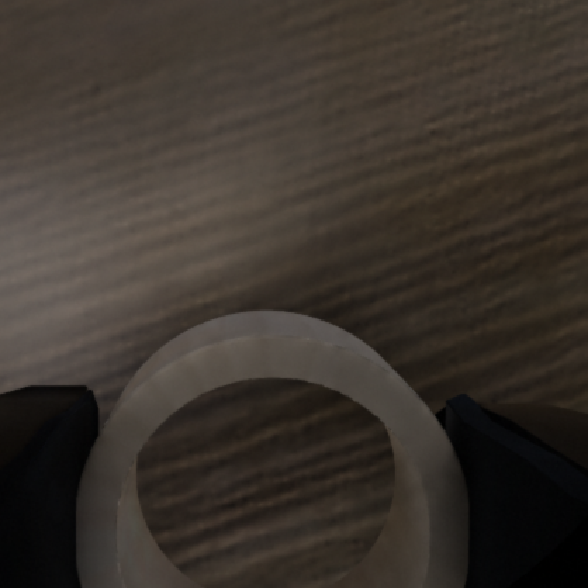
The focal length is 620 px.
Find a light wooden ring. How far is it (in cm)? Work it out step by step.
Position in the image: (419, 540)
Edges: (85, 462), (459, 462)
Size in the image = 459 - 85 = 374 px
Real size: about 3.9 cm
Depth = focal length * real size / size in the image = 620 * 3.9 / 374 = 6.5 cm
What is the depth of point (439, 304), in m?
0.111
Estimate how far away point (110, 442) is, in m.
0.064
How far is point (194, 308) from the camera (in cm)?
11.1
